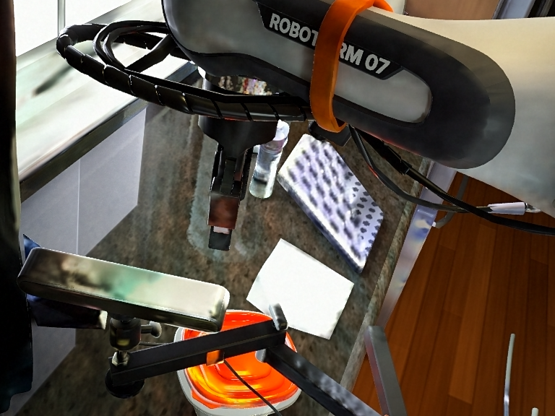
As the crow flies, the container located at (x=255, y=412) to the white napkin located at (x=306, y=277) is 37 centimeters.
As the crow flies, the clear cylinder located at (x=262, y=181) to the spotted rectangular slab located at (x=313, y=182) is 13 centimeters.
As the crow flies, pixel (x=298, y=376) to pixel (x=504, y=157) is 39 centimeters.
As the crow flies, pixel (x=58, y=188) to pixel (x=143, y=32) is 83 centimeters.
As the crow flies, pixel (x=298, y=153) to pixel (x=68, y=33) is 106 centimeters.
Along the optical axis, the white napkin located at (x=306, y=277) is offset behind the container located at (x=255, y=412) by 34 centimeters.
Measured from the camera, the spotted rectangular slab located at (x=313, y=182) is 135 centimeters away.
